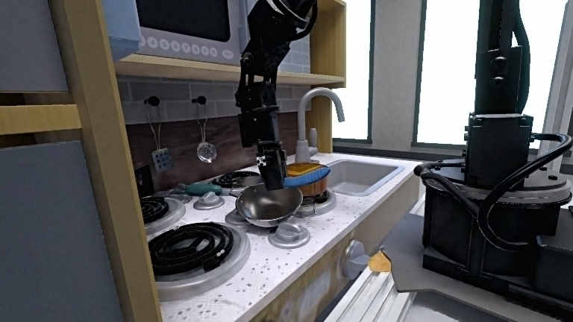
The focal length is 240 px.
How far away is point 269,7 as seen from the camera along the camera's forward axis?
0.25 metres

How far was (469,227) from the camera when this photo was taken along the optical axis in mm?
186

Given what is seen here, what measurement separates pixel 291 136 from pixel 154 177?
449 mm

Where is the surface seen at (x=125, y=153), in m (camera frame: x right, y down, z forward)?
(-0.081, -0.004, 0.122)

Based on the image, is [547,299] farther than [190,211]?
No

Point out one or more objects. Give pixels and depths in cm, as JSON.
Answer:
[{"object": "silver skimmer ladle", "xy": [205, 146], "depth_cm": 52.8}, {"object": "silver slotted spatula", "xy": [171, 162], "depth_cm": 46.6}, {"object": "silver pan", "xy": [262, 203], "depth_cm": 38.7}, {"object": "stove knob", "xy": [297, 231], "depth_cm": 30.4}, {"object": "panel knob", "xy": [355, 256], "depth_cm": 35.6}, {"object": "tap spout", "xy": [311, 92], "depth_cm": 62.3}]

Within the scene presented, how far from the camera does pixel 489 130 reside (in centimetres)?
16.2

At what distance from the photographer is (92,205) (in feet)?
0.43

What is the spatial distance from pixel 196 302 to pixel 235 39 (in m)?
0.41

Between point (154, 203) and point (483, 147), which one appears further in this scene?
point (154, 203)

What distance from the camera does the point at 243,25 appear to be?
429 millimetres

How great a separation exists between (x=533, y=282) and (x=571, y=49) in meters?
0.29

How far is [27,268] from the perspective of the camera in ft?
0.37

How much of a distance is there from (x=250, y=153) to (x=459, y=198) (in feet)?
1.87

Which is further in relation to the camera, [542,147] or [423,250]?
[542,147]

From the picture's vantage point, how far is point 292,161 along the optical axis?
2.455ft

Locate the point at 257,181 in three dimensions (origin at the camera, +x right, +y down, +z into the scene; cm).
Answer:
(-4.0, 2.8, 33.1)

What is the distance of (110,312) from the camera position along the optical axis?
5.59 inches
